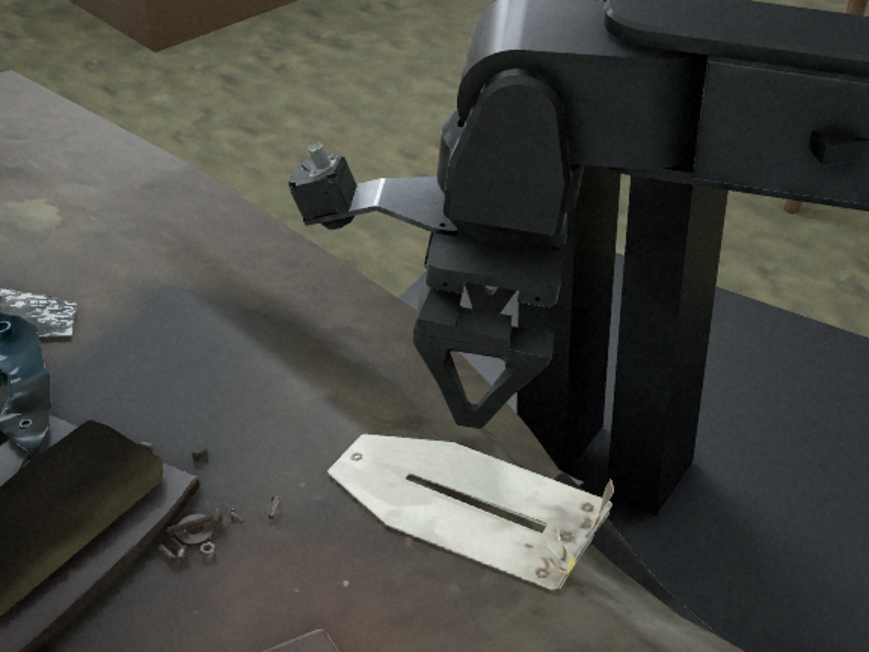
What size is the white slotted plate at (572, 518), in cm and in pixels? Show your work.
Actual span ≈ 16.8 cm
Opposite edges: (327, 473), (592, 538)
Span in the image = sqrt((592 - 327)^2 + (538 - 473)^2) = 273 px
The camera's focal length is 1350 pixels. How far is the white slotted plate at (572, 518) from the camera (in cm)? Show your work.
Distance from the camera = focal length * actual span / span in the image = 1350 * 16.8 / 273 = 83.1 cm
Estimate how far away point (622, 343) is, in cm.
110.0
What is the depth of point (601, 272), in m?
1.14
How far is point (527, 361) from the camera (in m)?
0.65
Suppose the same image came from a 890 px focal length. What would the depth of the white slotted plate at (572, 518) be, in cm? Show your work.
Distance from the camera = focal length * actual span / span in the image = 890 * 16.8 / 273 = 54.8 cm
